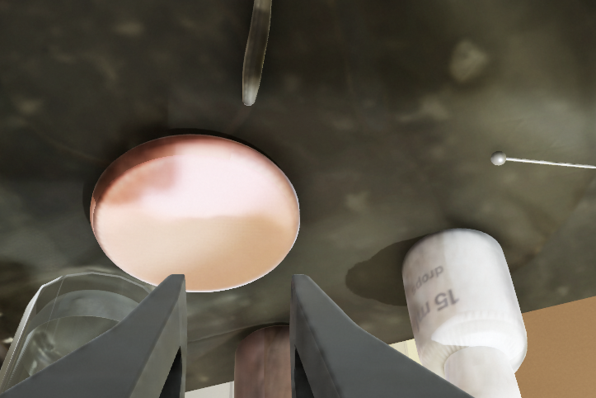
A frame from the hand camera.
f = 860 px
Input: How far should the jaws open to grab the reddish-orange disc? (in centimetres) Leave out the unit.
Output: 5.7
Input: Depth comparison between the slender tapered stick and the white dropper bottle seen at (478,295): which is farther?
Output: white dropper bottle
